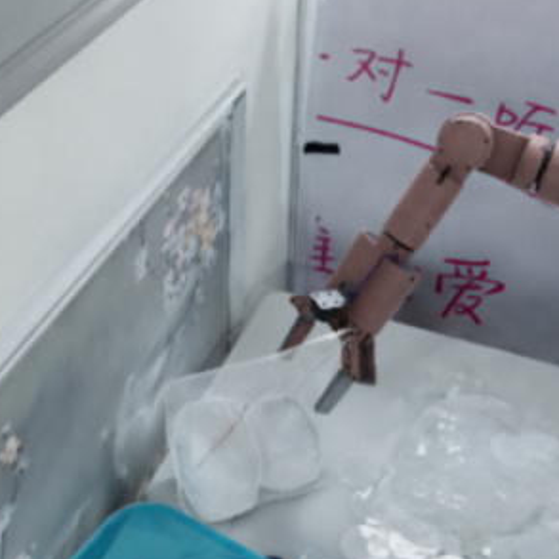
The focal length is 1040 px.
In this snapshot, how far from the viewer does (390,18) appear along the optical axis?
1302 millimetres

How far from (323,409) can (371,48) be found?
1.598 ft

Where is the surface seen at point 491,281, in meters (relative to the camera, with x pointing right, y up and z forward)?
(0.310, -0.002, 1.537)

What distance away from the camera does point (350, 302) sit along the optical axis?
112.3 centimetres

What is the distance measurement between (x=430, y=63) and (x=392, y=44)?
0.180ft

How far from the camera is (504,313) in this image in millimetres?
1570

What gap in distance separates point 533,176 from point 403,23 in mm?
326

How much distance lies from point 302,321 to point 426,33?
1.338ft

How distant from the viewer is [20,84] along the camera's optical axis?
2.487ft

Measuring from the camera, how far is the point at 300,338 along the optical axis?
1.205 metres

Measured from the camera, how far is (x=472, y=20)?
4.157 feet

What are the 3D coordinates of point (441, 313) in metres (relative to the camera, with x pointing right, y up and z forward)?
(0.248, -0.052, 1.612)

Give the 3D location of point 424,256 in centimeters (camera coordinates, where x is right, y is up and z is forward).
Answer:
(21.4, 3.5, 154.7)

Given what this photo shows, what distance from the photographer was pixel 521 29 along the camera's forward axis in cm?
125.4

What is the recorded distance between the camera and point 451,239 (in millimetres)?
1509

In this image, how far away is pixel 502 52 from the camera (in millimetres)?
1283
